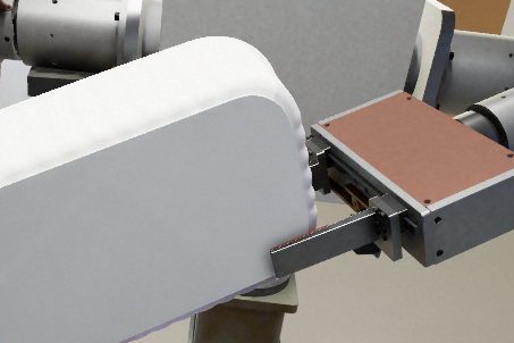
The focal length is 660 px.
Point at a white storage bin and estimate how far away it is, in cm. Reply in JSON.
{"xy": [117, 226], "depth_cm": 38.2}
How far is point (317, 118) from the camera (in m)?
0.77
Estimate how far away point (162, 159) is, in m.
0.37
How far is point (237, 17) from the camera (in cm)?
72.4
